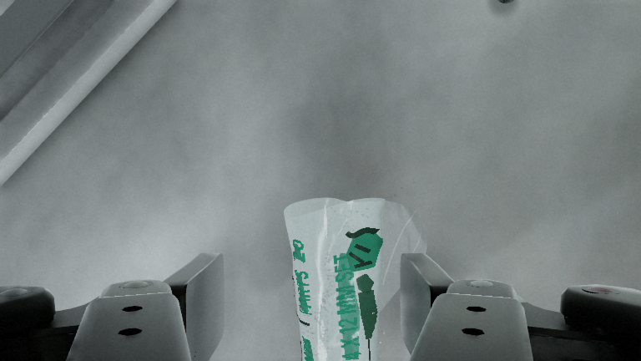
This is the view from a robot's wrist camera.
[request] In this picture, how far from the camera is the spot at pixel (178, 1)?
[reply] 15.6 cm
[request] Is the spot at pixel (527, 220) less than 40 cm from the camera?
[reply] yep
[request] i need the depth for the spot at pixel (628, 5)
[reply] 14.9 cm
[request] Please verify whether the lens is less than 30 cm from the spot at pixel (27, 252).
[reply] yep
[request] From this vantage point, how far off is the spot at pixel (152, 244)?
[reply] 16.2 cm
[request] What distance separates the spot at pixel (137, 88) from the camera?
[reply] 15.9 cm
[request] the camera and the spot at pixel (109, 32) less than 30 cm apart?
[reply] yep
